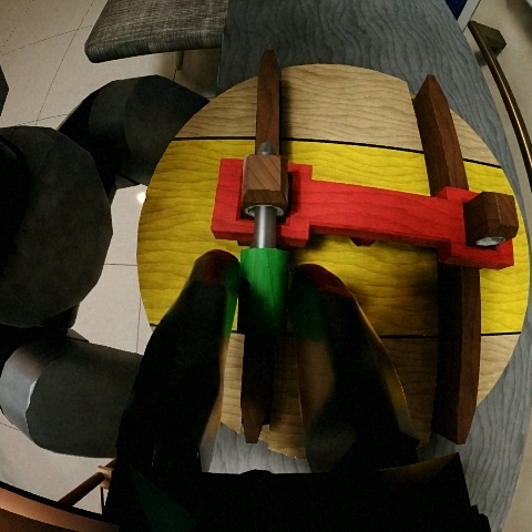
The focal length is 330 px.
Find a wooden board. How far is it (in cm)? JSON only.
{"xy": [372, 104], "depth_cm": 14.6}
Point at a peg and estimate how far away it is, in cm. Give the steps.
Pixel: (266, 295)
Edges: (240, 270), (288, 271)
Apparent span = √((288 − 240)² + (271 − 270)²) = 48 px
Physical span ≈ 1.4 cm
Distance = focal length × physical span ÷ apparent span = 330 × 1.4 ÷ 48 = 9.6 cm
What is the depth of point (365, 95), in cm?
14.7
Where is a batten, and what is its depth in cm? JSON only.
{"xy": [453, 350], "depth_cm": 10.9}
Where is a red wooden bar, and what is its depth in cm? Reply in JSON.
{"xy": [369, 204], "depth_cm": 10.6}
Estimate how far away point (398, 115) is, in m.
0.143
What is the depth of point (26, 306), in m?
0.168
